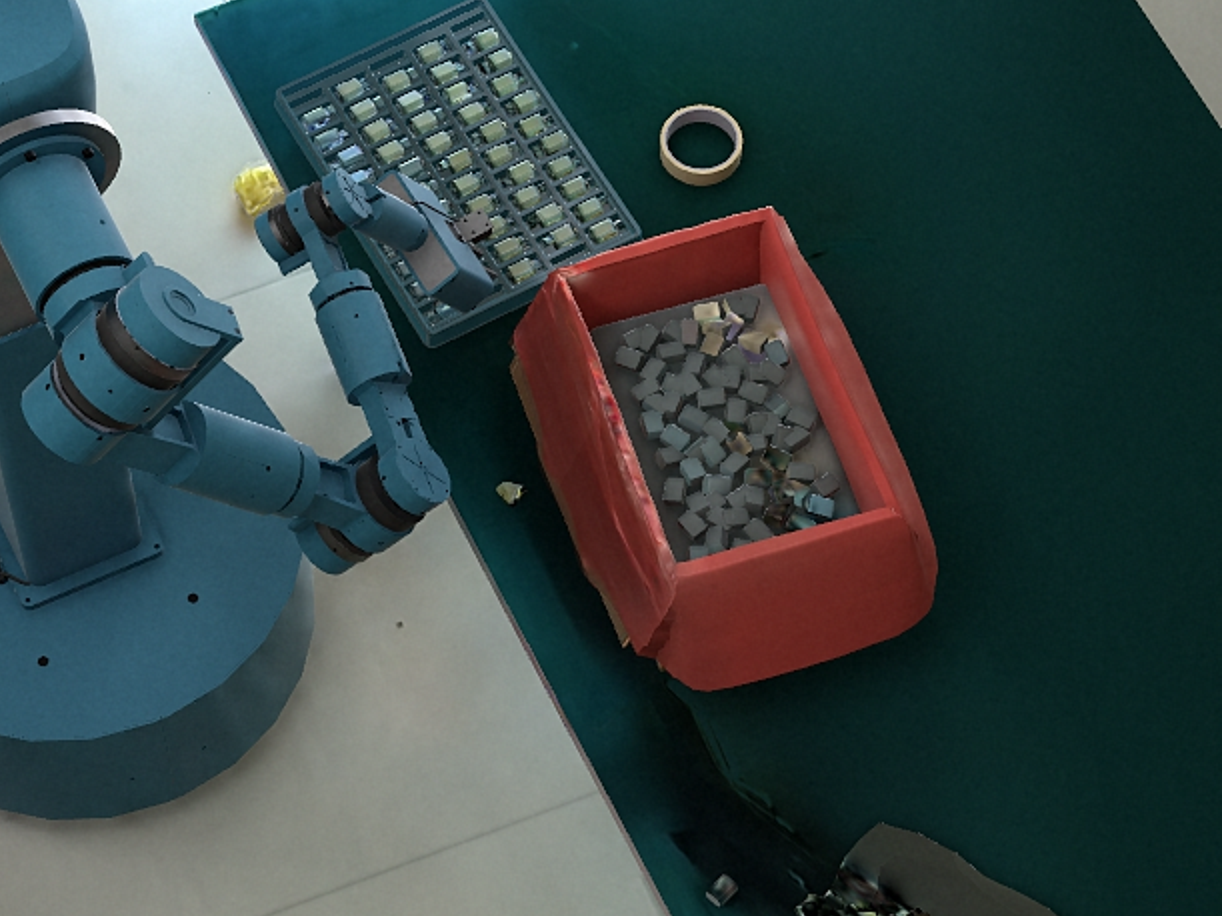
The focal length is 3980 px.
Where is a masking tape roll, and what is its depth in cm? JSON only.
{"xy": [689, 173], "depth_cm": 426.0}
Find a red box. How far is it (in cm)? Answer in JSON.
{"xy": [665, 369], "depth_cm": 400.2}
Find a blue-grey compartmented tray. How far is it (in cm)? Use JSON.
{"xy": [309, 87], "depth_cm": 433.1}
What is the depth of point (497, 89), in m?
4.32
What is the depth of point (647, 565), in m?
3.85
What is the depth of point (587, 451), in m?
3.94
